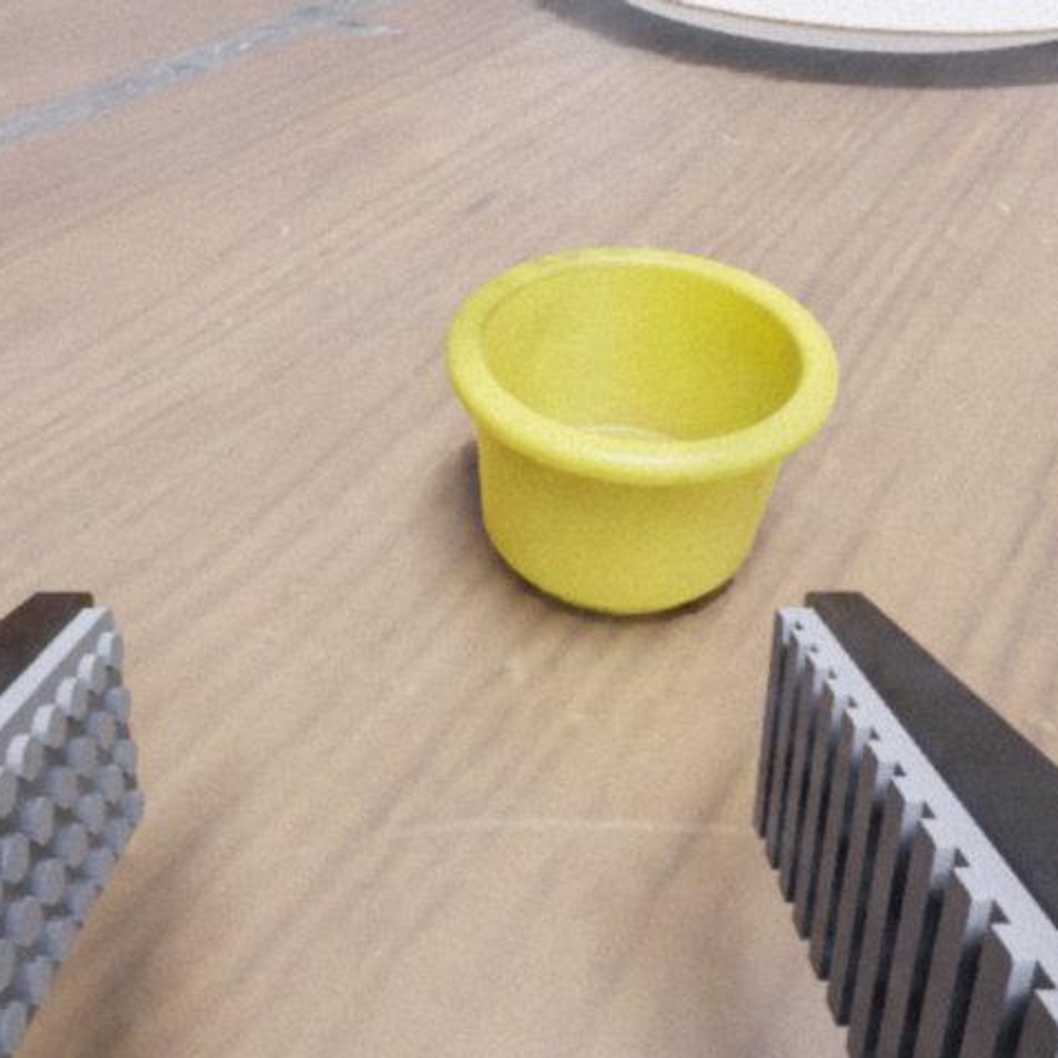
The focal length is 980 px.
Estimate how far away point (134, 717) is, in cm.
13.6
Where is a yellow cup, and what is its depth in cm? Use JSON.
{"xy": [653, 460], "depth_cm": 11.9}
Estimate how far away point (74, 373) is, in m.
0.194
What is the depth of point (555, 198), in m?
0.251
